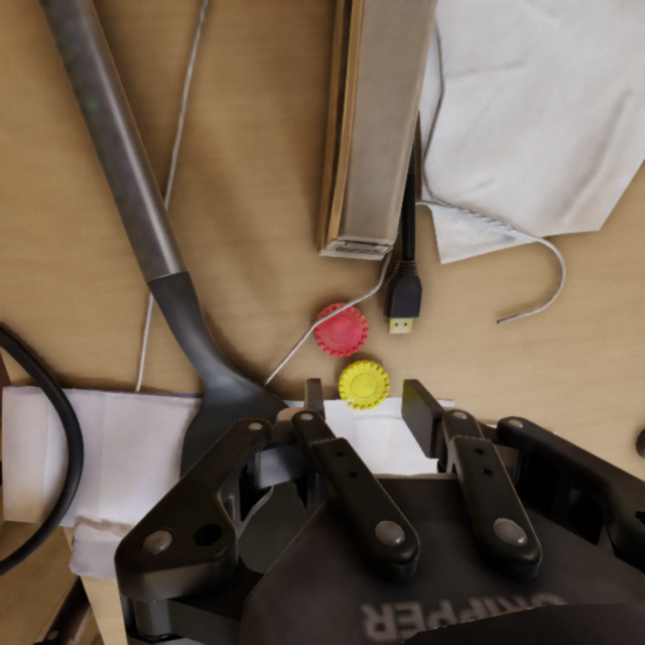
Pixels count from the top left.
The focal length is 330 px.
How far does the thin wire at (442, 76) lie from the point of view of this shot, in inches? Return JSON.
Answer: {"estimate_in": 6.4}
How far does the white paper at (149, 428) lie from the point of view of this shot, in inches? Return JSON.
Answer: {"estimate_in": 7.6}
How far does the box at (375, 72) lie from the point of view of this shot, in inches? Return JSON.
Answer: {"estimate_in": 5.0}
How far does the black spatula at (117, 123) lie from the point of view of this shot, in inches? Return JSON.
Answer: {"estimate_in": 5.4}
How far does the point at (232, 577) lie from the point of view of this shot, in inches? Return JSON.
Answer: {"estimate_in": 2.7}
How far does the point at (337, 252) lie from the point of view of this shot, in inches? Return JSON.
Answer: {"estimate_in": 6.9}
